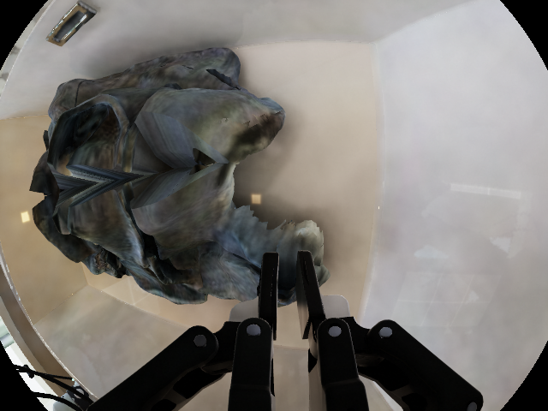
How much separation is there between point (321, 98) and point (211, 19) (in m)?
0.094

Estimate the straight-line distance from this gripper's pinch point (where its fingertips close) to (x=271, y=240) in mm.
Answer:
17

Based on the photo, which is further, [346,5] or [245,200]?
[245,200]

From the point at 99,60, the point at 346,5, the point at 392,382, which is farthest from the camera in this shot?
the point at 99,60

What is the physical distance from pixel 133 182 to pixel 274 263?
0.078 meters

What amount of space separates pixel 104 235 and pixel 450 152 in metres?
0.193

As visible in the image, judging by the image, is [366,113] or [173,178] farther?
[366,113]

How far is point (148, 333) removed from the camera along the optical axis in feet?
0.587

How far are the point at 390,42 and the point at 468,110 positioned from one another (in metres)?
0.074

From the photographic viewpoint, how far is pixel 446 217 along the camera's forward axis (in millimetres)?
88

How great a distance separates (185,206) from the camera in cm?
9.0

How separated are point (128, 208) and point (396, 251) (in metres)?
0.160

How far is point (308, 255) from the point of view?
94 mm

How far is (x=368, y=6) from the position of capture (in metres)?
0.075

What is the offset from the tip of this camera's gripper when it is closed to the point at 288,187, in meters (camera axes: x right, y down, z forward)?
(0.004, -0.043, 0.042)

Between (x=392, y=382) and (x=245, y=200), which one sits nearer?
(x=392, y=382)

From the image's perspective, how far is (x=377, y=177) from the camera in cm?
13.1

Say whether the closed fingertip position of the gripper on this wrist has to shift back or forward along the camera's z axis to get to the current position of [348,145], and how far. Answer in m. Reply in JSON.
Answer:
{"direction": "forward", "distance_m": 0.028}

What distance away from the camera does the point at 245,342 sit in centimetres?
5.6

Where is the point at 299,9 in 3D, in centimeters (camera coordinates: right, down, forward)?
(1.5, -11.9, 8.8)

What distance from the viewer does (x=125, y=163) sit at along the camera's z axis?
0.085 metres

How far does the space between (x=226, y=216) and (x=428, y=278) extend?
128mm

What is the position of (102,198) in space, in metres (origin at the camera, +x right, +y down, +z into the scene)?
(-0.085, -0.004, 0.080)

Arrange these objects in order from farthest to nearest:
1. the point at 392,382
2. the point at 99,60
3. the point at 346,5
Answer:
the point at 99,60 > the point at 346,5 > the point at 392,382

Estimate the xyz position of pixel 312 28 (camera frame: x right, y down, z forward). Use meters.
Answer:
(0.027, -0.121, 0.107)

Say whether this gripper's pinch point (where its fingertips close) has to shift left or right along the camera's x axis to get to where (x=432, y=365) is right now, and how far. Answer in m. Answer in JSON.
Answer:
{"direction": "right", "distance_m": 0.045}

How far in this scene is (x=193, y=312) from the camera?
0.184 m
